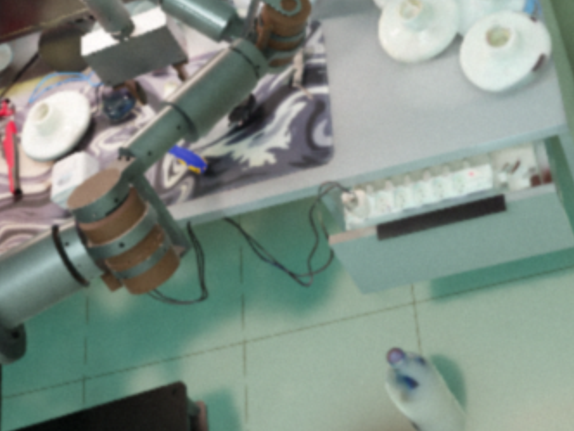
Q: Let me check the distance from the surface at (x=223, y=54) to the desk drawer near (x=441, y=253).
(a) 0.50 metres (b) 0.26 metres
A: a
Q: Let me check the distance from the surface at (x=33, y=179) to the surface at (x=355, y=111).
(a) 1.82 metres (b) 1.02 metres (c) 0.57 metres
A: c
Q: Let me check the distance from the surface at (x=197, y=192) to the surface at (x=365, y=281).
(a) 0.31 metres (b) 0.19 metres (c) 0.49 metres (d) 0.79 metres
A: a
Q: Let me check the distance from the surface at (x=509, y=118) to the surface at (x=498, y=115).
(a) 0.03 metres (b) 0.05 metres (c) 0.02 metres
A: c
